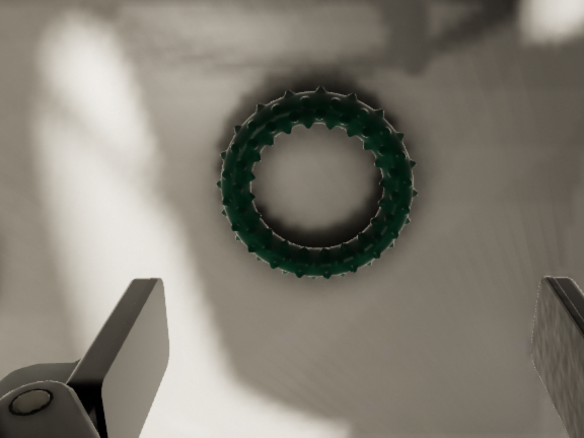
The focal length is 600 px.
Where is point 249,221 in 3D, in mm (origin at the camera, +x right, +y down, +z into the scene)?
(-13, 1, 190)

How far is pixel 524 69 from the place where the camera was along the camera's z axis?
0.177 meters

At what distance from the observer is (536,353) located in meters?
0.127

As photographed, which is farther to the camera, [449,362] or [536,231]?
[449,362]

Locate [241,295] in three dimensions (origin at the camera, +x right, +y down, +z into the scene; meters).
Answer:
(-0.018, 0.027, 0.211)

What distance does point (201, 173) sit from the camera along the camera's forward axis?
0.196m

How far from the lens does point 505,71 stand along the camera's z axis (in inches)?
6.98

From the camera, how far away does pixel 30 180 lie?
20.1cm

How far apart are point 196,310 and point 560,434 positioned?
145 mm

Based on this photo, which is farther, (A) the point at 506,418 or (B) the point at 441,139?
(A) the point at 506,418

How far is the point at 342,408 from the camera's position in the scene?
8.85 inches

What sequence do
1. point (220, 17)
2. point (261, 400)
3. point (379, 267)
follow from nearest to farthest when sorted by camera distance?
point (220, 17)
point (379, 267)
point (261, 400)

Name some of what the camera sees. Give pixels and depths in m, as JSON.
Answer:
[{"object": "green ring", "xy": [274, 121], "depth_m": 0.178}]

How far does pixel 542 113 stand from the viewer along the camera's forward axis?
0.181 m

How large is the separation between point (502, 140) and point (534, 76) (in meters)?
0.021

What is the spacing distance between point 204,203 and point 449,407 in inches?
4.66

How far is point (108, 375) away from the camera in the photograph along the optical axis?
0.097 m

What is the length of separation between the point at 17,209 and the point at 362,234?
0.378 feet
